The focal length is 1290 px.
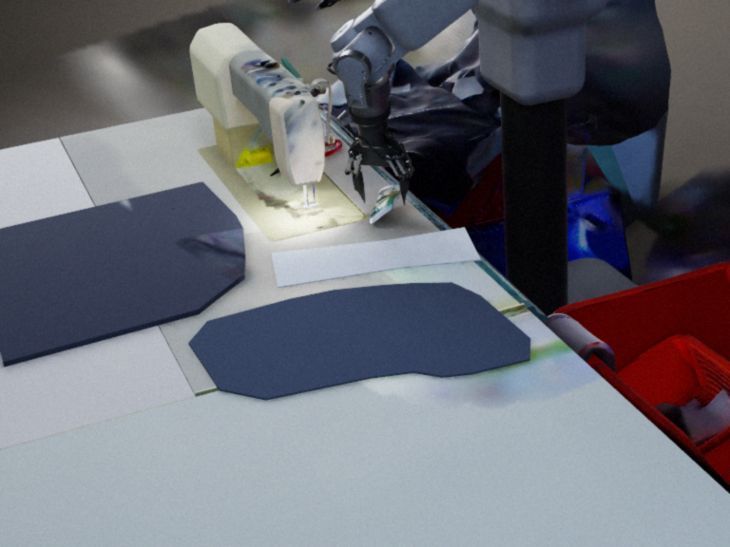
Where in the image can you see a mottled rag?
(387, 202)

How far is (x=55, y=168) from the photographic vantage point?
101.30 inches

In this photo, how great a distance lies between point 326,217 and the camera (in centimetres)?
227.1

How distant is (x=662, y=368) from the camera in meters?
2.335

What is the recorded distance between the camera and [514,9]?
231.4 cm

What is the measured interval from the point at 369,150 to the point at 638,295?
550 mm

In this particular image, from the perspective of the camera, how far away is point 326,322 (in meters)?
1.938

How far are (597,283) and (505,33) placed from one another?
75.1 cm

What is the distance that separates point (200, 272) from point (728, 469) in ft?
3.008

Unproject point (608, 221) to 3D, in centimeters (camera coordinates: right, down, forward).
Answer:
(61.1, -13.0, 323.8)

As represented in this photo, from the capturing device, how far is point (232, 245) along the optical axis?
2181 millimetres

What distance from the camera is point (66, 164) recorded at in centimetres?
258.7

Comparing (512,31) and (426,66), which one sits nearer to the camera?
(512,31)

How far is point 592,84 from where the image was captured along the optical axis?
3.180 metres

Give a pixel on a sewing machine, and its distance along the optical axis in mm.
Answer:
(260, 92), 2243 mm

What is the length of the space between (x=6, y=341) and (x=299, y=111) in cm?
60.7

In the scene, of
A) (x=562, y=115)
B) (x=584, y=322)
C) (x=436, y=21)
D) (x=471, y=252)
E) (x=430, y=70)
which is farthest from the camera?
(x=430, y=70)

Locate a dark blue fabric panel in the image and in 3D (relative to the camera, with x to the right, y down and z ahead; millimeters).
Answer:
(453, 315), at (132, 63, 1926)

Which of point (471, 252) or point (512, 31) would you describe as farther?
point (512, 31)

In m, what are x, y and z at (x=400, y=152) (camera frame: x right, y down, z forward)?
(0.060, -0.203, 2.160)
